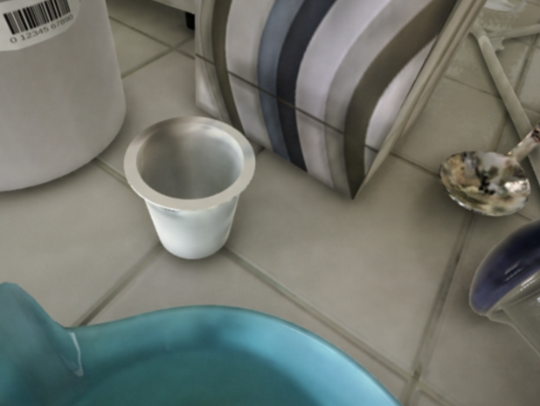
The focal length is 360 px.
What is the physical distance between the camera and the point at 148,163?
0.439 ft

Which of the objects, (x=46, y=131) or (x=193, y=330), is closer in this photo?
(x=193, y=330)

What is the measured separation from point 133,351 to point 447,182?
165 mm

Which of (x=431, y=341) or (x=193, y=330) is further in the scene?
(x=431, y=341)

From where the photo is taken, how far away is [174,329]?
79mm

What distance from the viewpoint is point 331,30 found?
5.41 inches

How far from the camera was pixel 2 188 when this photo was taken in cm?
15.5

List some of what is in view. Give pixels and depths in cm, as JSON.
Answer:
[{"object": "plastic clothes hanger", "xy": [508, 94], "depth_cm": 25.7}, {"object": "small white cup", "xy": [192, 153], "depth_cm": 14.8}, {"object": "utensil", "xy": [483, 194], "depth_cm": 19.8}]

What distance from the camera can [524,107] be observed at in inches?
10.41

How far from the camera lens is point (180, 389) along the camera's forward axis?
0.330 feet

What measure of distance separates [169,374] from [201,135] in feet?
0.29

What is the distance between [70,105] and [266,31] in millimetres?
92

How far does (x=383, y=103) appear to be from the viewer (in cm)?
14.4

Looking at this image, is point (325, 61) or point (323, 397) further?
point (325, 61)

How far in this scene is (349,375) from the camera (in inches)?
3.05

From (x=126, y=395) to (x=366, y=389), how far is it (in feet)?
0.19

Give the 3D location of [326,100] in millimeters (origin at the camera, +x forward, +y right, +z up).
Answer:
(158, 25, 46)

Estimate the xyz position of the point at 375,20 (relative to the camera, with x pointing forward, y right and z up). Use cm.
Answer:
(12.6, 3.7, 6.5)
